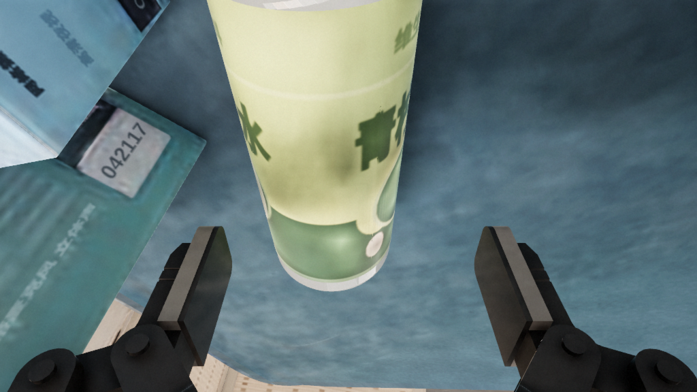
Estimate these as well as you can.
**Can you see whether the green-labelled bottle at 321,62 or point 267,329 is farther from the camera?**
Point 267,329

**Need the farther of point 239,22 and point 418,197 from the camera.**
Point 418,197

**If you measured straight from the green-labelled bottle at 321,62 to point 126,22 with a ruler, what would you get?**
7.8 cm

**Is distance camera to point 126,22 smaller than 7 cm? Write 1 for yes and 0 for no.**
0

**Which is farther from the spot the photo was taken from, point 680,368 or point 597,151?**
Point 597,151

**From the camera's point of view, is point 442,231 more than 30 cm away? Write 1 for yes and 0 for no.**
0

